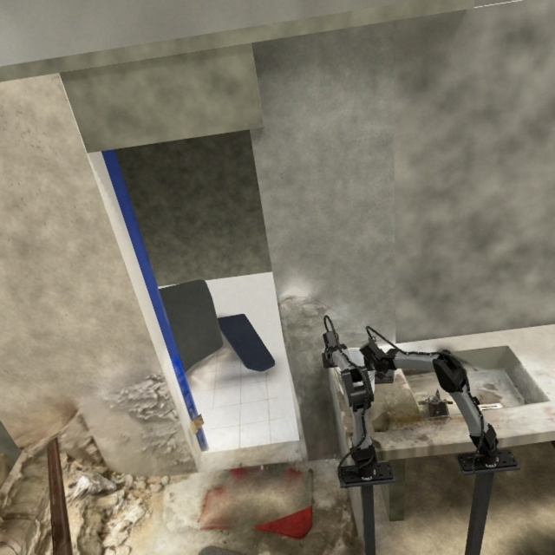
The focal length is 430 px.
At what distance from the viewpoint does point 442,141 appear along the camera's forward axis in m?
1.817

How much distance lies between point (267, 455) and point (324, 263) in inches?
57.05

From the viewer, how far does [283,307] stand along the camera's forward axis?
7.089 ft

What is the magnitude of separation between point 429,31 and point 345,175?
60.8cm

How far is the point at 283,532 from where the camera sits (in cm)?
236.2

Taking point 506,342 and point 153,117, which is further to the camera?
point 506,342

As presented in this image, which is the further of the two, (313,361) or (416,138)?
(313,361)

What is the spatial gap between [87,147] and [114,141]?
11.8 cm

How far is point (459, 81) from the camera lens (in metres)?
1.708

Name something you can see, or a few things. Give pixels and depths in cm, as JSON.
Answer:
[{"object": "dark grey mechanical component", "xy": [432, 408], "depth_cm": 201.9}, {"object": "red flat triangle", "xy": [297, 529], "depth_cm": 236.3}]

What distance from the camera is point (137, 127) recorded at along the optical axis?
5.639 ft

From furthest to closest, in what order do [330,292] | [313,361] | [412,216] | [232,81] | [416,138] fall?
[313,361] > [330,292] > [412,216] > [416,138] > [232,81]

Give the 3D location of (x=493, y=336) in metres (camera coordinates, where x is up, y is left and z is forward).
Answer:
(-0.306, -1.130, 2.259)

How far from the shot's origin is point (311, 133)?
1775 millimetres

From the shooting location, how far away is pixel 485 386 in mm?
2177

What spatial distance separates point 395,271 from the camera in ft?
6.911

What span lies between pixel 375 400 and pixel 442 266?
2.359 feet

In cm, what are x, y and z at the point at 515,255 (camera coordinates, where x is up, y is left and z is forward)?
(10.6, -114.4, 207.9)
